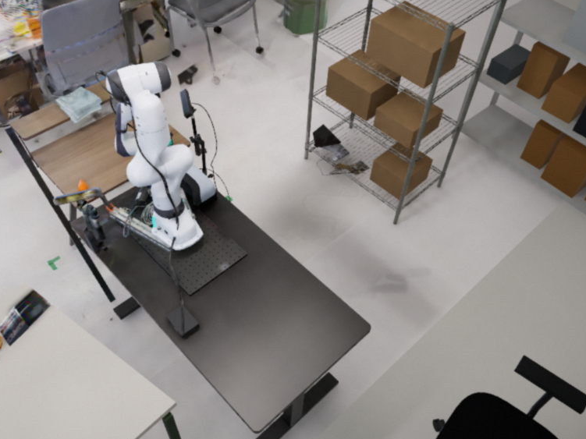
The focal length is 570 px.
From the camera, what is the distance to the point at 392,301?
3.089m

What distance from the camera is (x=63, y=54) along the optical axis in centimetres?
328.5

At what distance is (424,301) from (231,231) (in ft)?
4.073

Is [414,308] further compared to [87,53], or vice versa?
[87,53]

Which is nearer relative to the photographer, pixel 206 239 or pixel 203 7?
pixel 206 239

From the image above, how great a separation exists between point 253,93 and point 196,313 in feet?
7.779

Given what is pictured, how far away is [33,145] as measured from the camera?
3.743 meters

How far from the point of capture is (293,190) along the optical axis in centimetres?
357.7

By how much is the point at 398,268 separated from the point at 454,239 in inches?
16.67

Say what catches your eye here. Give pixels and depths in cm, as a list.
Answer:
- light blue towel [84,106]: 271.3 cm

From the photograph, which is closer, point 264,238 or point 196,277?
point 196,277

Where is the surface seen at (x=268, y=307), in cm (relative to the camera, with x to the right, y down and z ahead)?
(-9.8, 34.6, 222.2)

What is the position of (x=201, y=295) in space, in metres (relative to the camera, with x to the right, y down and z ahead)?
(-0.361, 0.303, 2.242)

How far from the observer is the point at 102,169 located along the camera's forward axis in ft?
8.724

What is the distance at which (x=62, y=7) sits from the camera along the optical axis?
10.036ft

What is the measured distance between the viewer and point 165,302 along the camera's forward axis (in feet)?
7.265

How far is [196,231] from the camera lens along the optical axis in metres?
2.320

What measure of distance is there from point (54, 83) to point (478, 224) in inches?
106.63
